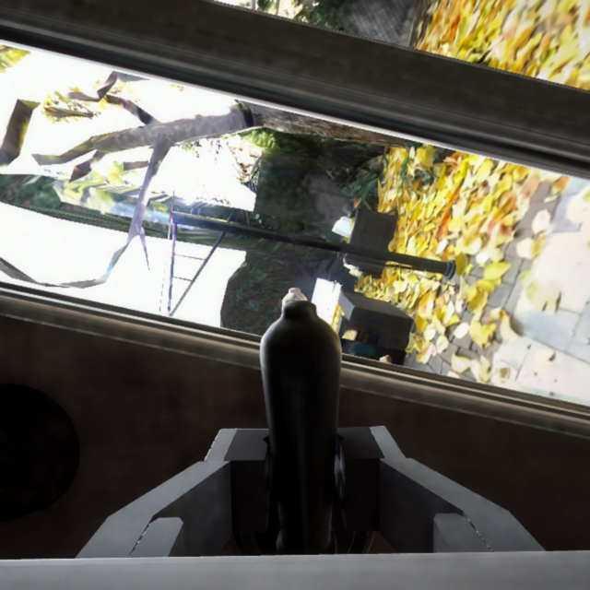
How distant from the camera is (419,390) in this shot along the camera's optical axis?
0.135 m

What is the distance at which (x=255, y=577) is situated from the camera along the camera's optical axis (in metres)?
0.030

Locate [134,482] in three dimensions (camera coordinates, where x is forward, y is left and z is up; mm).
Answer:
(131, 77, -90)

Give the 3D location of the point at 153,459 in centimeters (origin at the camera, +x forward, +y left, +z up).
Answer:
(13.0, 6.7, -7.8)

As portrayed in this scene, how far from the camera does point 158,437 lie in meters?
0.130

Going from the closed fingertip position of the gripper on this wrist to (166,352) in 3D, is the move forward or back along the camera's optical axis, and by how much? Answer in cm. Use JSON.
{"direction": "forward", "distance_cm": 4.5}

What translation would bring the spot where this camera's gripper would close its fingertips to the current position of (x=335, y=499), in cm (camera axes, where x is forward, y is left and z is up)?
(3.8, -1.5, -4.4)

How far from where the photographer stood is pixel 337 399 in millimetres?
69

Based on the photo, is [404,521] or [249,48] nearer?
[404,521]

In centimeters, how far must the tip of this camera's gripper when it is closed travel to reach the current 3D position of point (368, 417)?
5.9

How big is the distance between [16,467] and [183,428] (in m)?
0.067

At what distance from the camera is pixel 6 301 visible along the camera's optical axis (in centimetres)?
13.0

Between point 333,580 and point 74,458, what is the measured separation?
153mm

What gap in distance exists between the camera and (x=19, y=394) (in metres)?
0.125

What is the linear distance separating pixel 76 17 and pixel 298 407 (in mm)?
192

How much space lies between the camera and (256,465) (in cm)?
6.5

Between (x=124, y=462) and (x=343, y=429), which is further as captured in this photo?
(x=124, y=462)

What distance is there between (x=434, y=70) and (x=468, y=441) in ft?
0.572

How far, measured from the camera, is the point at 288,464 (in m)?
0.066

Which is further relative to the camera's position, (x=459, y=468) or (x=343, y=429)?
(x=459, y=468)

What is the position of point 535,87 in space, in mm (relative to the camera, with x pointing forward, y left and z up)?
(127, -112, 97)

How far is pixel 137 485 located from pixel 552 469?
201 millimetres

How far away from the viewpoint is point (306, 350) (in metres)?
0.062

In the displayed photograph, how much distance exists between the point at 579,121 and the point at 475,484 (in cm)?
17.9

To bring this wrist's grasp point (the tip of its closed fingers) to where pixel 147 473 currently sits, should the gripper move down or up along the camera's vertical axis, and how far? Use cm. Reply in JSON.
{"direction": "down", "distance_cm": 3.8}
